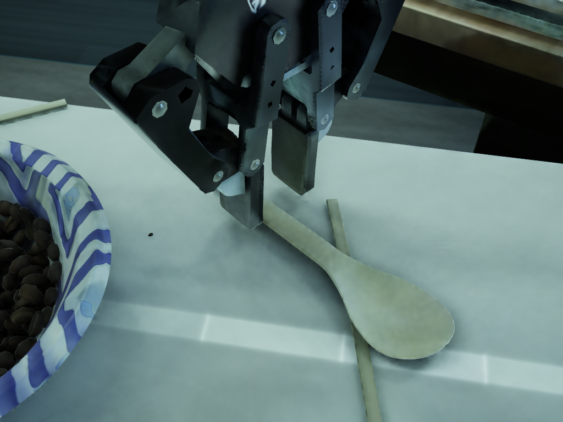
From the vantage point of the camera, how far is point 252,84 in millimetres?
228

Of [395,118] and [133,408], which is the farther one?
[395,118]

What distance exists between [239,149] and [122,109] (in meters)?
0.059

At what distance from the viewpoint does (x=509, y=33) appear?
59.6 centimetres

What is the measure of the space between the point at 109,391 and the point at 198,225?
87 millimetres

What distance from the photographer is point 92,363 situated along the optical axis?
0.840ft

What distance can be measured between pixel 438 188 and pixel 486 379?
0.103 meters

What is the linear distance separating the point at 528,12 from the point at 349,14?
384mm

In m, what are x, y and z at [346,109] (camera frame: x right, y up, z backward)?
(0.169, 0.264, -1.716)

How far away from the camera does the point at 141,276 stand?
0.933 ft

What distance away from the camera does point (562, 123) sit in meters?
0.625

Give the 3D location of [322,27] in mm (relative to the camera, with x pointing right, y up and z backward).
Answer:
(14, 64, -231)

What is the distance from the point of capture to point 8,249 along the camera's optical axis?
0.265 metres

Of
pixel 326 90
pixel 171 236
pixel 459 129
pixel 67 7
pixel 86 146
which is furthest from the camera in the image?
pixel 67 7

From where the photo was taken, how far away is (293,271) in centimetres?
28.8

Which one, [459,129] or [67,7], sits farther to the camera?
[67,7]

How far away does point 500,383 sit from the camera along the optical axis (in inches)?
10.01
